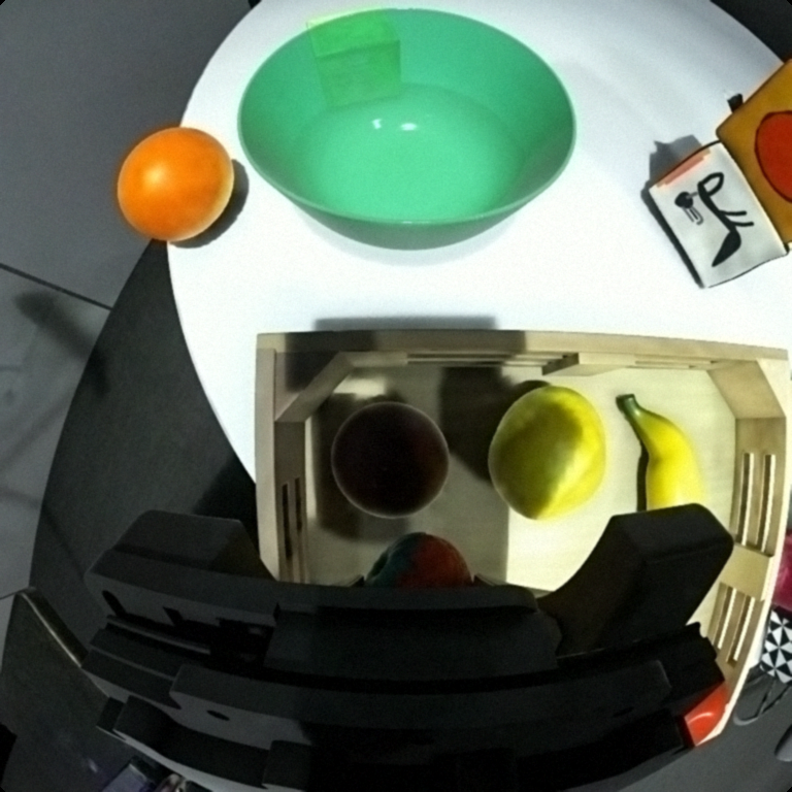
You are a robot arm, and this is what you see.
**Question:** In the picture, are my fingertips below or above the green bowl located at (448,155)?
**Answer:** Below.

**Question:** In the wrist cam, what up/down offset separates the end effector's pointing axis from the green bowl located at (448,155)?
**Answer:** Up: 190 mm.

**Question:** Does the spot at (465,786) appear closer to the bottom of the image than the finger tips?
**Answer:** Yes.

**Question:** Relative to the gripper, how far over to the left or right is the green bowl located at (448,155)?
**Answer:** Right: 19 mm.

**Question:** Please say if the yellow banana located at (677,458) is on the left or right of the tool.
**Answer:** Right.

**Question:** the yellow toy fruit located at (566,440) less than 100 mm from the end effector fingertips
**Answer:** Yes.

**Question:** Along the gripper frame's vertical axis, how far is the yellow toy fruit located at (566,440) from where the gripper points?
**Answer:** Up: 60 mm.

